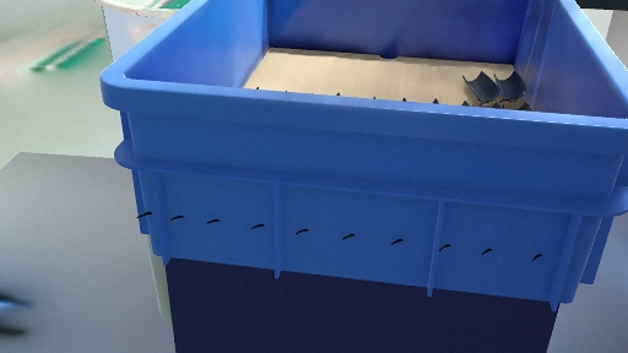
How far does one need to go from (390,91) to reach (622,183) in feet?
1.288

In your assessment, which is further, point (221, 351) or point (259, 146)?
point (221, 351)

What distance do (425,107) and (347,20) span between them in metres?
0.533

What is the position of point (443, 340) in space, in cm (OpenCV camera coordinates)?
(11.9, 15.1, 58.6)

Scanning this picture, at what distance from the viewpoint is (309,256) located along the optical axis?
549mm

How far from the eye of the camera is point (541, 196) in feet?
1.575

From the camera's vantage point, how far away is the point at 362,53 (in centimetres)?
96.9

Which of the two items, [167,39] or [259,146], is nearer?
[259,146]

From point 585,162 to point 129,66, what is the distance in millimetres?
357

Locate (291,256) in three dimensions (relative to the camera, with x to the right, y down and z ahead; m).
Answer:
(-0.020, 0.070, 0.552)

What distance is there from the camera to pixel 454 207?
1.636ft

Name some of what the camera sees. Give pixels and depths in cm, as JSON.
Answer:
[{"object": "dark navy curved shell", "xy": [516, 87], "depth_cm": 84.3}]

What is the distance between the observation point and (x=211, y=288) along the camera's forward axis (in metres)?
0.599

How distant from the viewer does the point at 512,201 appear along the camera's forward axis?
47.3 cm

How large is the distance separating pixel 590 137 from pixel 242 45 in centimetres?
50.9

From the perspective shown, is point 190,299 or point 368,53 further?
point 368,53

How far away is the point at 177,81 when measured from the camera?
61.0 cm

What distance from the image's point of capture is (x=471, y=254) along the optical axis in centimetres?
52.0
